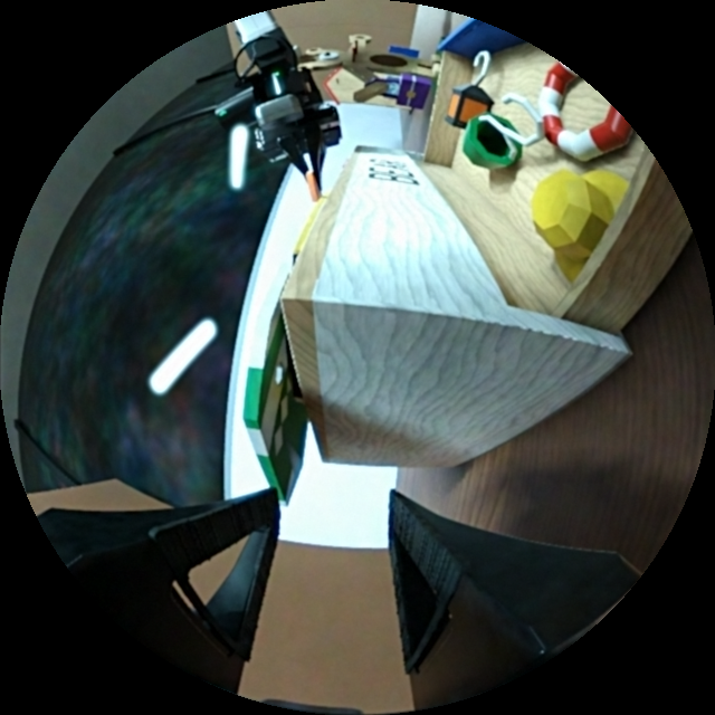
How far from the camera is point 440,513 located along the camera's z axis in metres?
0.235

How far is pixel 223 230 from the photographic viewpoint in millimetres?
629

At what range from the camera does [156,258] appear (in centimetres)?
60.4

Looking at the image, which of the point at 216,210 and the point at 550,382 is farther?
the point at 216,210

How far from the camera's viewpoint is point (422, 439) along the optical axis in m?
0.136

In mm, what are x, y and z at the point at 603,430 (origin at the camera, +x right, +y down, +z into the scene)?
(115, 34, 70)

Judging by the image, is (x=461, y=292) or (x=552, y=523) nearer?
(x=461, y=292)

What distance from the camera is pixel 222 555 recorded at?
307 millimetres

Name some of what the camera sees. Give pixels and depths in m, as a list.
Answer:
- bucket (494, 136): 0.117 m
- lantern (466, 104): 0.121 m

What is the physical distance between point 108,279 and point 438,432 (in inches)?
46.16

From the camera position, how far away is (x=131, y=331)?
555mm

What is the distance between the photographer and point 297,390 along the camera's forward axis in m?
0.103

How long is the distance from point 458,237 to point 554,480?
0.448 ft

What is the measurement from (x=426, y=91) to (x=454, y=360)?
0.423 meters

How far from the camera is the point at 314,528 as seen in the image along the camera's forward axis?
1.449 ft

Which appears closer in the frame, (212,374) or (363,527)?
(363,527)

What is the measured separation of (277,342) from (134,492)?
74.3 cm

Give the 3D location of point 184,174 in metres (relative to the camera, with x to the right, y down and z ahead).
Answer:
(-0.763, -0.807, 0.687)
